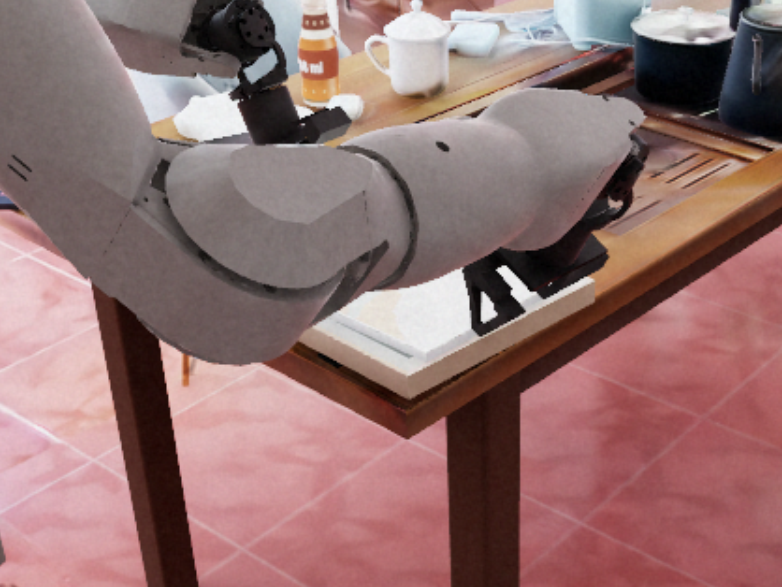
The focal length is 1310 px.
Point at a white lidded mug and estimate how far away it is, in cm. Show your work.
Position in the image: (406, 73)
Endpoints: (378, 67), (447, 66)
Apparent span = √((447 − 378)² + (67 − 66)²) = 69 px
Actual span ≈ 10.4 cm
Depth = focal length × actual span ÷ apparent span = 1310 × 10.4 ÷ 69 = 197.4 cm
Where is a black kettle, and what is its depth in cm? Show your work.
Position in the image: (773, 64)
Endpoints: (768, 136), (773, 28)
Apparent span = √((773 − 768)² + (136 − 28)²) = 108 px
Actual span ≈ 15.5 cm
Depth = focal length × actual span ÷ apparent span = 1310 × 15.5 ÷ 108 = 188.0 cm
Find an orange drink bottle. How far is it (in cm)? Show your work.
Position in the image: (318, 83)
Endpoints: (315, 9), (320, 106)
Apparent span = √((320 − 315)² + (106 − 9)²) = 97 px
Actual span ≈ 13.7 cm
Depth = focal length × actual span ÷ apparent span = 1310 × 13.7 ÷ 97 = 185.0 cm
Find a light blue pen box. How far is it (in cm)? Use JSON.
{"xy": [580, 21], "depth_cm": 207.3}
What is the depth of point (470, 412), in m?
1.346
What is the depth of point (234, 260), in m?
0.682
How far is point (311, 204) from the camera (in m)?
0.715
